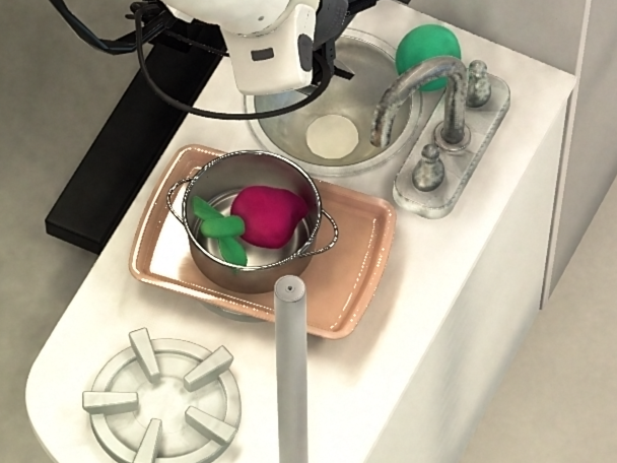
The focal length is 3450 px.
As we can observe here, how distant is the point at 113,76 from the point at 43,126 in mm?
97

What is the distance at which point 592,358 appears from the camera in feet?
11.629

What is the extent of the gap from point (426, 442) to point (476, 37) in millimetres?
386

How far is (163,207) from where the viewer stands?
3.083 meters

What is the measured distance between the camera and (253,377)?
302.9 cm

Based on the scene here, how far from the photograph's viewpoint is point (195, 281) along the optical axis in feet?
9.994

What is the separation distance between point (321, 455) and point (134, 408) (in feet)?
0.548

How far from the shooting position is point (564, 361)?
3.543 m

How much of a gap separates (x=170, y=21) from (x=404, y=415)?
0.421m

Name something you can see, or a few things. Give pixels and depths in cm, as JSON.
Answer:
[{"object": "pink plush toy", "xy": [272, 218], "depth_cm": 302.9}, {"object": "toy tap knob", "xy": [432, 173], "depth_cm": 308.8}, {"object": "toy tap spout", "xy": [416, 81], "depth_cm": 299.7}]

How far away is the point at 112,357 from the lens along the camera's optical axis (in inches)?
119.09

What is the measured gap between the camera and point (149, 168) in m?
3.621

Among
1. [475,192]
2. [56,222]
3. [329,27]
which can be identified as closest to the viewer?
[329,27]

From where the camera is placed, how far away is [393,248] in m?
3.098

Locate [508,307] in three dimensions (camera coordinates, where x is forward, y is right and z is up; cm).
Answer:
(339.2, 19.7, -7.4)

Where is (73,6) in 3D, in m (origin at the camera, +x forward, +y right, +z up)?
(3.765, -0.256, 0.245)

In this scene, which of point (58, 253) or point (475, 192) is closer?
point (475, 192)

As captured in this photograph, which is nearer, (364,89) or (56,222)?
(364,89)
